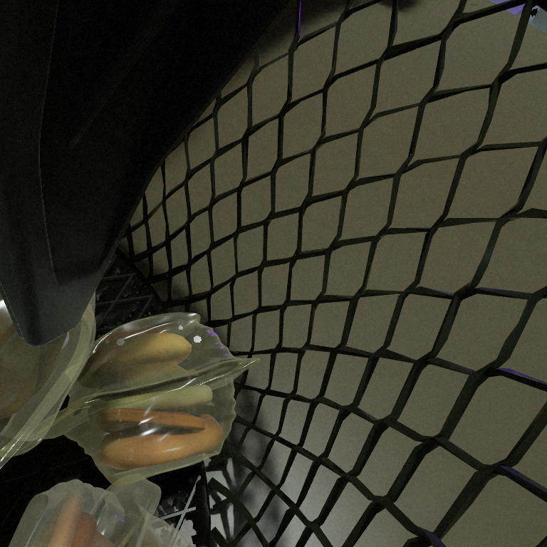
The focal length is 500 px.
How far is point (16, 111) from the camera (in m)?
0.04
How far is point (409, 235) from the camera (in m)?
0.19
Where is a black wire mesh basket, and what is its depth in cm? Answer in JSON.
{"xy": [115, 307], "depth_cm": 14.4}
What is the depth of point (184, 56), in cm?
6.6
